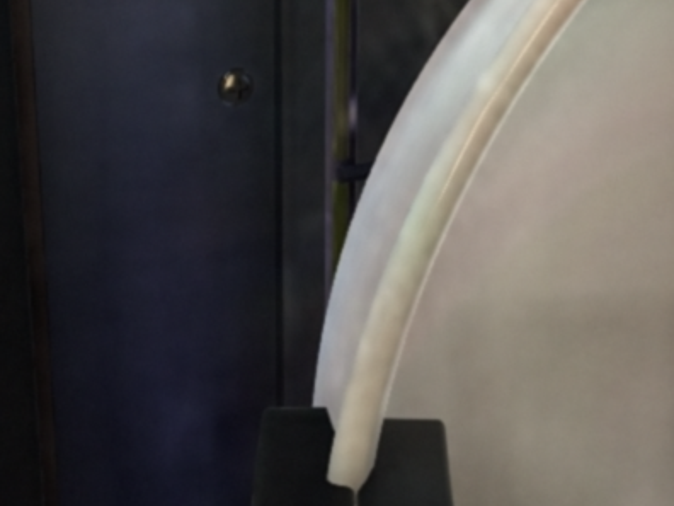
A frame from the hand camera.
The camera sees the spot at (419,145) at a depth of 5.8in.
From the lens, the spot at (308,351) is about 11.0in away.
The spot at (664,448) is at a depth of 8.3in.
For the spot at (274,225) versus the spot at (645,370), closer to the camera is the spot at (645,370).
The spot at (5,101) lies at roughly 9.4in from the camera.
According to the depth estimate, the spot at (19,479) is 10.2in from the camera.
